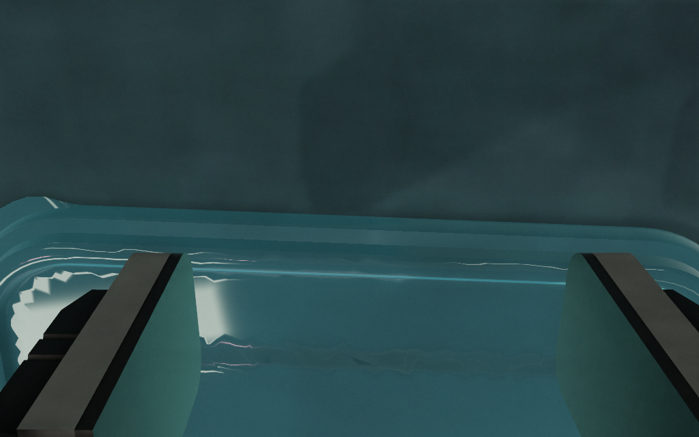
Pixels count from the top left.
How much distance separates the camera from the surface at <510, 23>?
I'd say 11.3 centimetres.

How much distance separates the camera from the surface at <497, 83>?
I'd say 11.7 centimetres.

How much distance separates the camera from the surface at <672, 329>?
I'd say 7.4 centimetres.

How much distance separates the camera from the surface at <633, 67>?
I'd say 11.6 centimetres.

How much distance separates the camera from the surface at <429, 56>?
I'd say 11.5 centimetres.

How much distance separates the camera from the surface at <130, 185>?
I'd say 12.4 centimetres.

